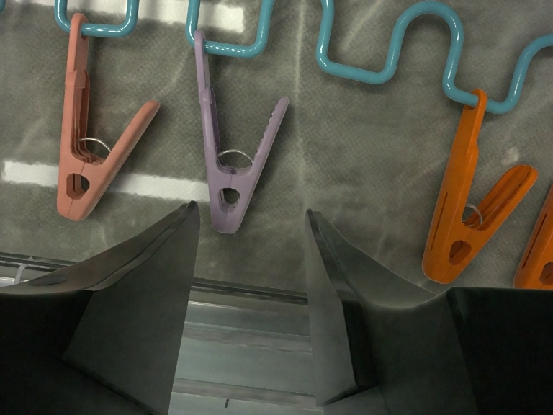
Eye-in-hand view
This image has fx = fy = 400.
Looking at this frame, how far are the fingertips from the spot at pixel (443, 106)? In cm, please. 8.9
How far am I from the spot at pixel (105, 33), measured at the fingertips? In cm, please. 8.1
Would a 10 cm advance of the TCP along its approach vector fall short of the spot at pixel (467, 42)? No
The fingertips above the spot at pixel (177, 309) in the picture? Yes
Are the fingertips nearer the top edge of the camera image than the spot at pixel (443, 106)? No
